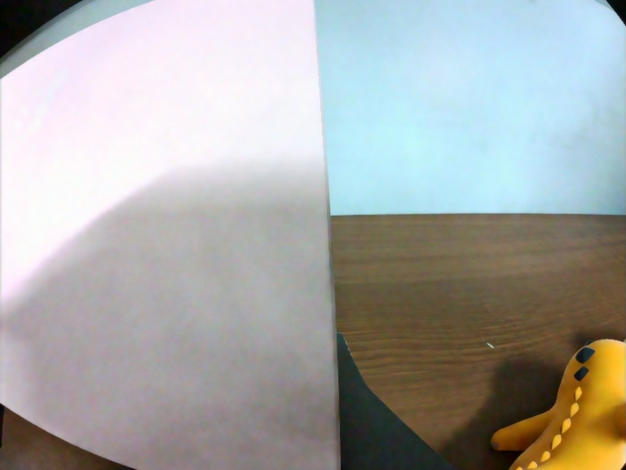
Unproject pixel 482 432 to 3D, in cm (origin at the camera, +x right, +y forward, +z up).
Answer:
(10.3, 13.2, -12.0)

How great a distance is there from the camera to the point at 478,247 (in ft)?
1.015

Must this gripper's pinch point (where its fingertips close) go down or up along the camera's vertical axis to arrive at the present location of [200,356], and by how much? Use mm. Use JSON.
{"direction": "up", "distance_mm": 25}

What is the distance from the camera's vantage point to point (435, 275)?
273 mm

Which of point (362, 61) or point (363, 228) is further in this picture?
point (363, 228)

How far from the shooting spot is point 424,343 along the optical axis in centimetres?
20.2

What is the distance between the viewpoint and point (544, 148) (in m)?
0.328

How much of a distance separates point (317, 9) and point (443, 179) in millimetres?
268

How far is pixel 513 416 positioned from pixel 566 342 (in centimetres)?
9.6

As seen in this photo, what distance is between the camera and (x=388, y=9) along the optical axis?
26.6 cm

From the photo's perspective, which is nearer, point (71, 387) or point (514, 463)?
point (71, 387)

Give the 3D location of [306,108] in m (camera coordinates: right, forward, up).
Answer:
(-0.001, 0.040, 0.018)

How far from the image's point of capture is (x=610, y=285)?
0.215 m

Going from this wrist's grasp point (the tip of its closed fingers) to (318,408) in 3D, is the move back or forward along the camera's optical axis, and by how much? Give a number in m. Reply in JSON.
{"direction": "back", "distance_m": 0.067}

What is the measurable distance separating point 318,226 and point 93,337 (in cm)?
3.5

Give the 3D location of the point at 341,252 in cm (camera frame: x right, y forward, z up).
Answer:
(3.1, 32.0, -1.9)

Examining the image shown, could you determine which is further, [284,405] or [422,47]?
[422,47]

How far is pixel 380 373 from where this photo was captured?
0.604ft

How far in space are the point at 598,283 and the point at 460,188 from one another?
22.6cm

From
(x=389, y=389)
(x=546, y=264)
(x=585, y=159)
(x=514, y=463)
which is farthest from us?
(x=585, y=159)

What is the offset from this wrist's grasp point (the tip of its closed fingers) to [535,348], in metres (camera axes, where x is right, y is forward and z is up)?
(0.174, 0.081, -0.050)

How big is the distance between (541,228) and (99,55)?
0.479 metres

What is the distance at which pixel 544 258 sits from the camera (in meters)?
0.277

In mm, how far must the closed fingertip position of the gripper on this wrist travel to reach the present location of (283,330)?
71

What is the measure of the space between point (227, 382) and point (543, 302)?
301 mm

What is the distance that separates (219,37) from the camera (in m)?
0.047

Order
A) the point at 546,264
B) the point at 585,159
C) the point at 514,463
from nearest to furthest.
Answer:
the point at 514,463 < the point at 546,264 < the point at 585,159
